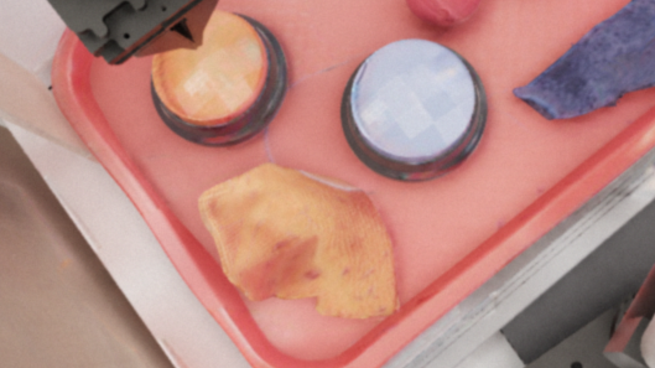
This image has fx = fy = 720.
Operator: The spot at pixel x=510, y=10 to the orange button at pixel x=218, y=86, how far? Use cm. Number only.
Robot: 18.6
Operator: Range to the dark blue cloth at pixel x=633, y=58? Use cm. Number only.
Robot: 41.3
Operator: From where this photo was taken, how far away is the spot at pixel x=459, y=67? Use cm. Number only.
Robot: 41.1
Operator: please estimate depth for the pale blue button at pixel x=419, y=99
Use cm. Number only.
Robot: 40.6
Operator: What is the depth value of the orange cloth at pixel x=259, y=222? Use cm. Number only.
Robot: 42.4
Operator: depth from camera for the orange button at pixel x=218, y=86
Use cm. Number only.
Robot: 42.7
